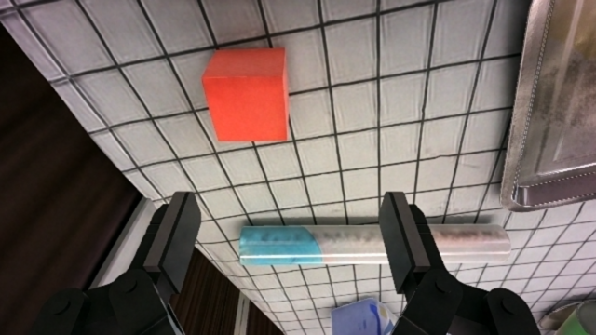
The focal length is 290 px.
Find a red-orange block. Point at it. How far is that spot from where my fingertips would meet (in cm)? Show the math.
Where the fingertips would meet: pixel (289, 194), depth ~ 13.8 cm
Red-orange block: pixel (247, 76), depth ~ 17.6 cm
Forward = object depth - fingertip depth = 17.6 - 13.8 = 3.8 cm
Right of the fingertips ~ -2.7 cm
Down from the fingertips ~ -6.8 cm
Distance = sqrt(forward**2 + right**2 + down**2) = sqrt(3.8**2 + (-2.7)**2 + (-6.8)**2) = 8.2 cm
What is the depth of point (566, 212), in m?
0.34
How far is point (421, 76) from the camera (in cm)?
22.6
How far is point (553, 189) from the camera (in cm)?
30.0
